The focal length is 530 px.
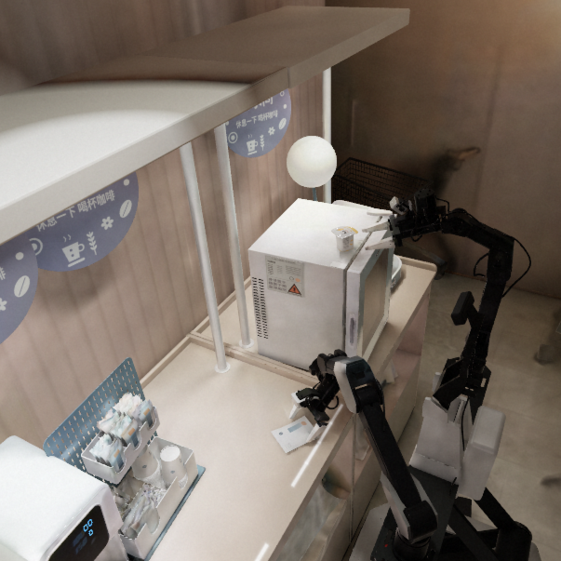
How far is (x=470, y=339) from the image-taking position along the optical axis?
4.086 feet

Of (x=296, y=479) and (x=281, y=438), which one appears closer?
(x=296, y=479)

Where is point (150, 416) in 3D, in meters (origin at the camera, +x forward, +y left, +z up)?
(1.297, 0.319, -0.333)

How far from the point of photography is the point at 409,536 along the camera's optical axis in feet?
3.927

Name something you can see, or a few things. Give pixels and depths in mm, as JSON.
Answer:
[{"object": "white packet", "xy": [290, 432], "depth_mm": 1605}]

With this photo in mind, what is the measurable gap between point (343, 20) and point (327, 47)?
407mm

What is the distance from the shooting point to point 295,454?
1.549 meters

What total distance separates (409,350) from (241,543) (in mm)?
1488

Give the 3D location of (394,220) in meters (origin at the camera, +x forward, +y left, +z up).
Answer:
(1.544, -0.331, 0.173)

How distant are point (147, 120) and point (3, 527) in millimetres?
827

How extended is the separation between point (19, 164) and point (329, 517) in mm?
1609

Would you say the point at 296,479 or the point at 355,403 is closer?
the point at 355,403

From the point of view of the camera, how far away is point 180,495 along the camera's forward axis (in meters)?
1.426

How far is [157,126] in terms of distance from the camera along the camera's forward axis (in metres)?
0.921

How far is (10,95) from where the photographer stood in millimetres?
1146

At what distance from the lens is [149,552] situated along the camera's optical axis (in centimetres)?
132.9

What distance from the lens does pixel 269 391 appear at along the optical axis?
5.781ft
